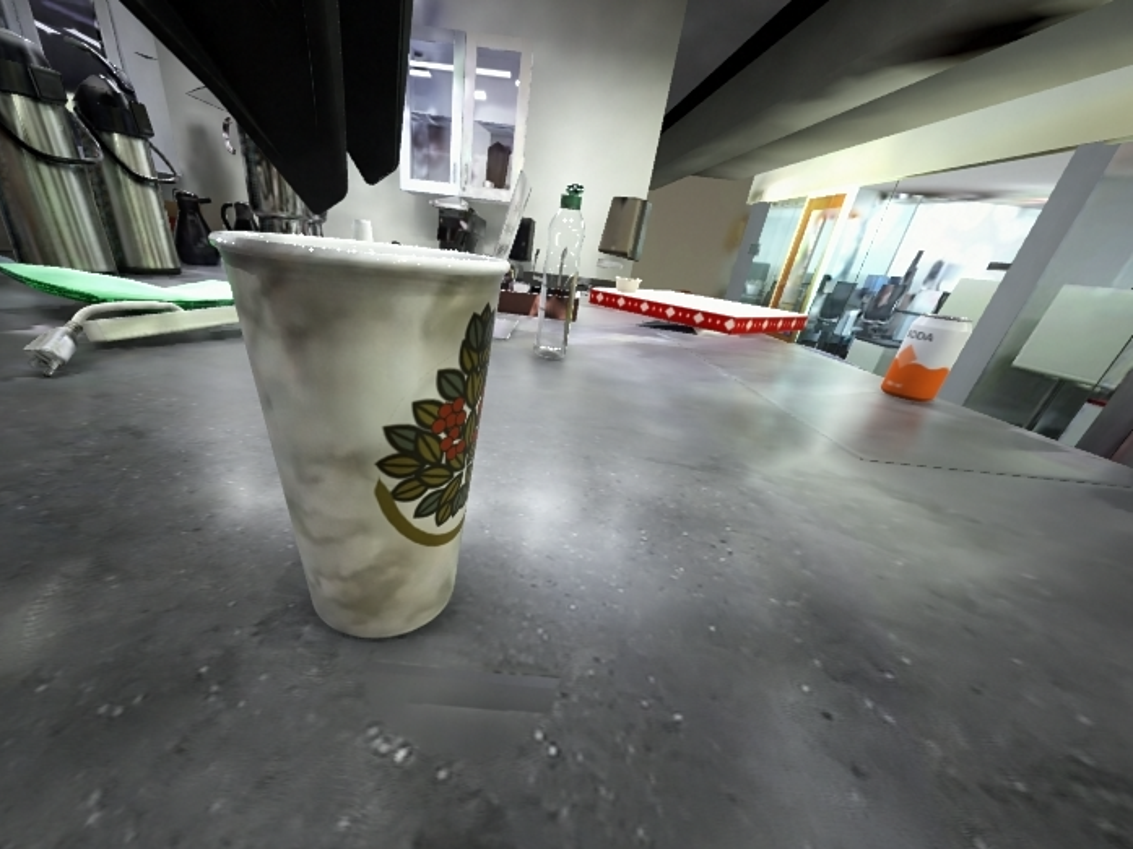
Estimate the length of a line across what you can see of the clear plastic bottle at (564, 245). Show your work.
Actual size: about 24.5 cm
Edge pixels: (550, 357), (572, 183)
Size in the image = sqrt((572 - 550)^2 + (357 - 183)^2) = 175 px
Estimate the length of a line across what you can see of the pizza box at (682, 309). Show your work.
Actual size: about 64.0 cm
Edge pixels: (590, 294), (799, 330)
Size in the image = sqrt((799 - 590)^2 + (330 - 294)^2) = 212 px
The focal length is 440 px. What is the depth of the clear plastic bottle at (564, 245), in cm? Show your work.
Depth = focal length * actual size / size in the image = 440 * 24.5 / 175 = 61.6 cm
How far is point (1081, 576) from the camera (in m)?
0.281
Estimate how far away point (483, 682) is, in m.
0.172
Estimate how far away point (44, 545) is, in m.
0.214
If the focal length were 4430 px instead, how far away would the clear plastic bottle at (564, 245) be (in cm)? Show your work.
Depth = focal length * actual size / size in the image = 4430 * 24.5 / 175 = 620.2 cm
